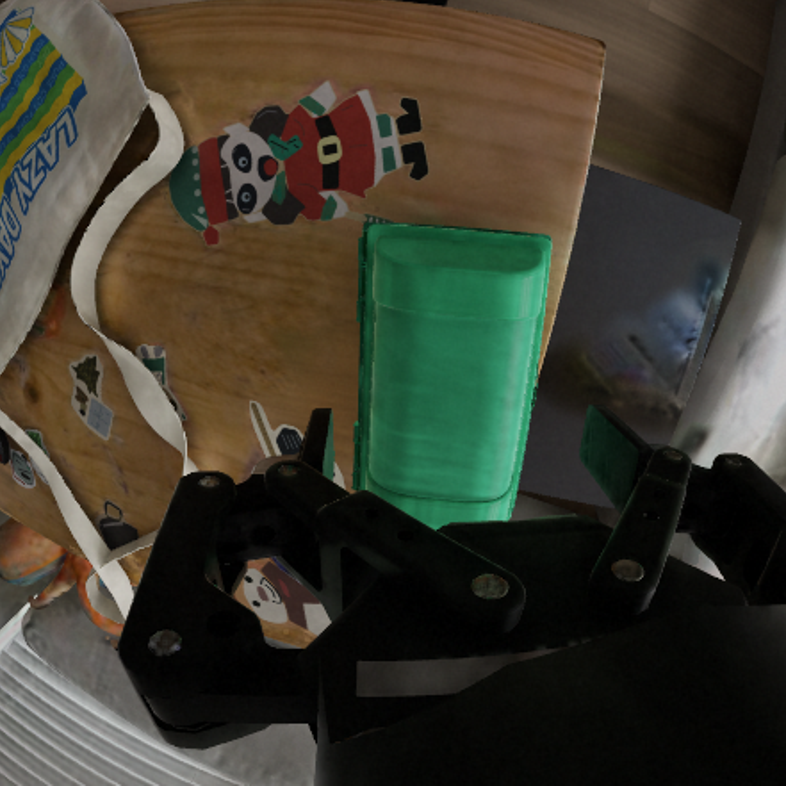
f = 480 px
the green box at column 433, row 355/the cream tote bag at column 29, row 57 closer to jaws: the green box
range to point column 311, row 65 from gripper tips: 21.3 centimeters
point column 239, row 6 forward distance from tips along the gripper's pointing direction: 13.0 centimeters
depth to point column 462, row 466: 18.4 centimeters
side shift to align with point column 239, row 6: 11.3 centimeters left
left/right shift for point column 462, row 466: 0.5 centimeters right
